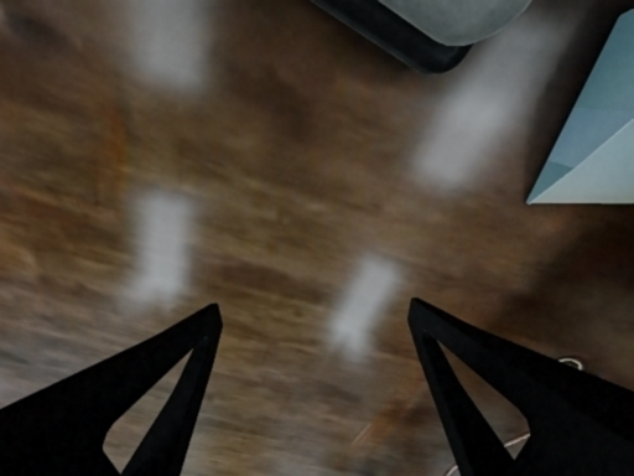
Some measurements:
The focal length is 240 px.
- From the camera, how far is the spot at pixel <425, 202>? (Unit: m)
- 0.408 m.
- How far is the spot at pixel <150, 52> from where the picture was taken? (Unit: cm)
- Around 31.9 cm.
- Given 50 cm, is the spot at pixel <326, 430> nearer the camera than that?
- Nope.
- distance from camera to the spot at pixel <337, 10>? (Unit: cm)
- 23.4 cm from the camera.
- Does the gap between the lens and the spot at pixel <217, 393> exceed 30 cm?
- Yep.
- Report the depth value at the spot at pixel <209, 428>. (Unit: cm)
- 84.5 cm, roughly.
